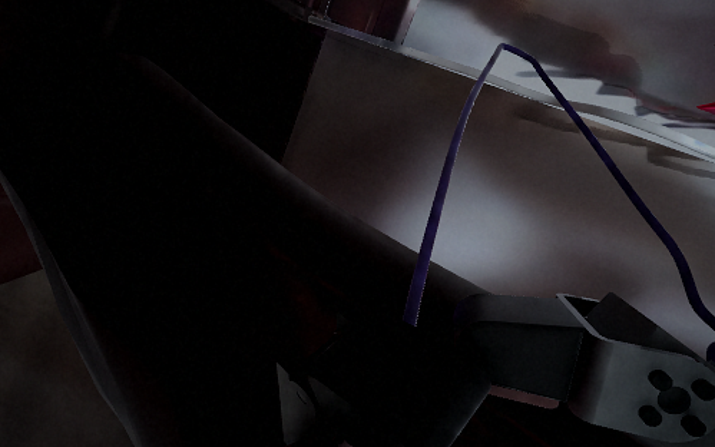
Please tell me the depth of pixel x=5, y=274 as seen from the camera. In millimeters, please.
664
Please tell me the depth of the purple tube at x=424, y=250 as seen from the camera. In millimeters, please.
149
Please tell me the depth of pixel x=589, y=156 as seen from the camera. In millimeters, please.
634
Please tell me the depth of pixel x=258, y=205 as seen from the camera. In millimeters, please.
418
